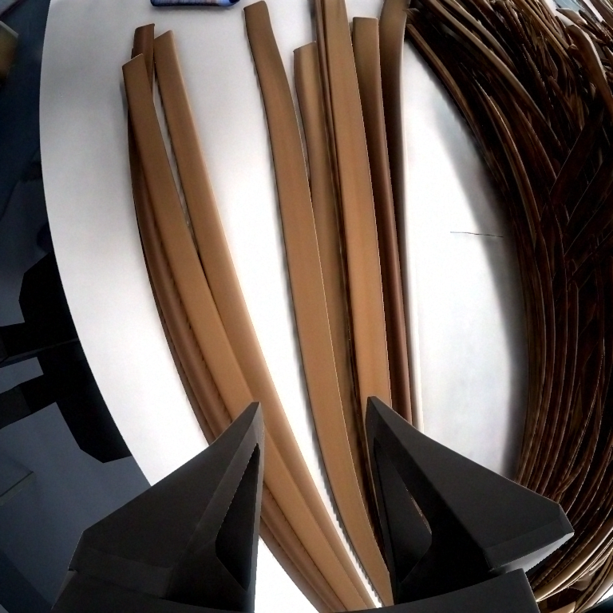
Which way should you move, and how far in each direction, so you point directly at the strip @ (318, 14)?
0.9 centimetres to the right, 20.1 centimetres up
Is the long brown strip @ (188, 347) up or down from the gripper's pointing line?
down
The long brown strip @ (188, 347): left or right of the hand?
left
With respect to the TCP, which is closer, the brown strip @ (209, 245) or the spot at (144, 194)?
the brown strip @ (209, 245)
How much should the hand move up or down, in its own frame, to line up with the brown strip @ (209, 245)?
4.1 centimetres up
